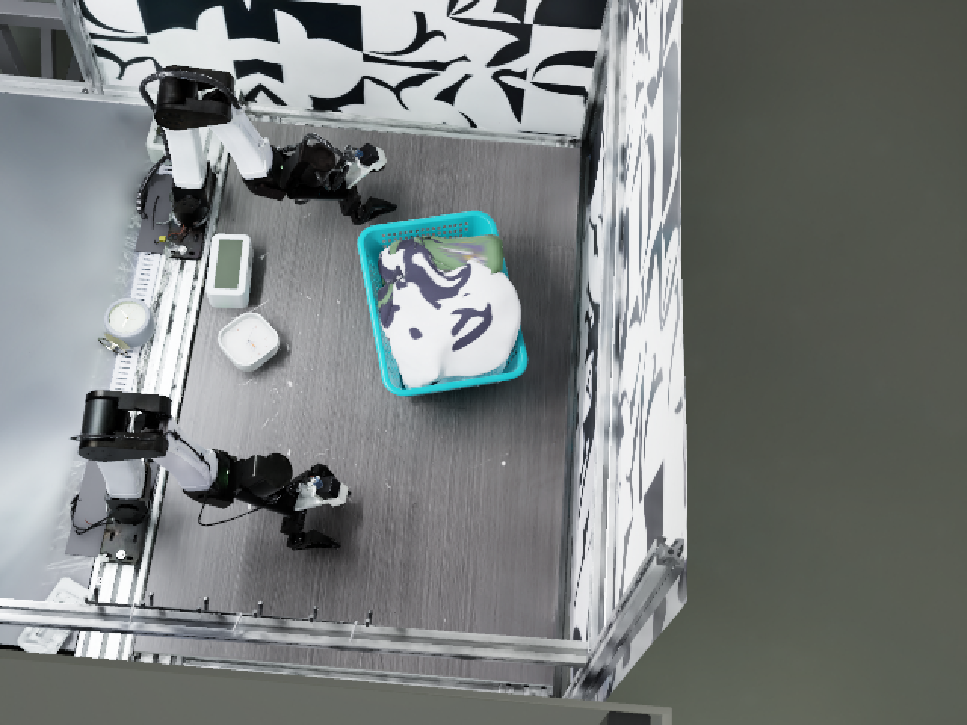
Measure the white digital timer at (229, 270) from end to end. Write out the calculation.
Physical size ≈ 14.3 cm
Edge pixels: (225, 307), (233, 234)
Size in the image = sqrt((233 - 225)^2 + (307 - 234)^2) = 73 px
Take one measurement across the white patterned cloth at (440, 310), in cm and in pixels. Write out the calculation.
Physical size ≈ 25.2 cm
Edge pixels: (381, 320), (518, 299)
Size in the image = sqrt((518 - 381)^2 + (320 - 299)^2) = 139 px
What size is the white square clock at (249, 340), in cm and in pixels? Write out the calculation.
Physical size ≈ 9.6 cm
Edge pixels: (229, 357), (269, 324)
Size in the image = sqrt((269 - 229)^2 + (357 - 324)^2) = 52 px
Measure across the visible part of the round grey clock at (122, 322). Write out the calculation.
Physical size ≈ 9.3 cm
Edge pixels: (108, 308), (144, 344)
Size in the image = sqrt((144 - 108)^2 + (344 - 308)^2) = 51 px
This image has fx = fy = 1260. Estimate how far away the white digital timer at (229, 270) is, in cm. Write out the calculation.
Distance from the camera = focal length * physical size / size in the image = 1260 * 14.3 / 73 = 246.8 cm
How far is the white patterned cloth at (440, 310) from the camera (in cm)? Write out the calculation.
Distance from the camera = focal length * physical size / size in the image = 1260 * 25.2 / 139 = 228.4 cm
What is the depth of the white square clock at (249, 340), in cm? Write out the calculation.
Distance from the camera = focal length * physical size / size in the image = 1260 * 9.6 / 52 = 232.6 cm
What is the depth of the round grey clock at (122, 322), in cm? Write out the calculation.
Distance from the camera = focal length * physical size / size in the image = 1260 * 9.3 / 51 = 229.8 cm
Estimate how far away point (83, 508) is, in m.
2.20
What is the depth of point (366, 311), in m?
2.41
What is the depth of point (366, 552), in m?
2.20
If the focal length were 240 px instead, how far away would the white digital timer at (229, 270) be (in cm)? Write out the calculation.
Distance from the camera = focal length * physical size / size in the image = 240 * 14.3 / 73 = 47.0 cm
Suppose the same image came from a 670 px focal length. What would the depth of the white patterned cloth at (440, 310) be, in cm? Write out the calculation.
Distance from the camera = focal length * physical size / size in the image = 670 * 25.2 / 139 = 121.5 cm
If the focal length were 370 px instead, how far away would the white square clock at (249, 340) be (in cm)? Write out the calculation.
Distance from the camera = focal length * physical size / size in the image = 370 * 9.6 / 52 = 68.3 cm
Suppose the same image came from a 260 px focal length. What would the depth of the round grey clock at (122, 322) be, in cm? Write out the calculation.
Distance from the camera = focal length * physical size / size in the image = 260 * 9.3 / 51 = 47.4 cm
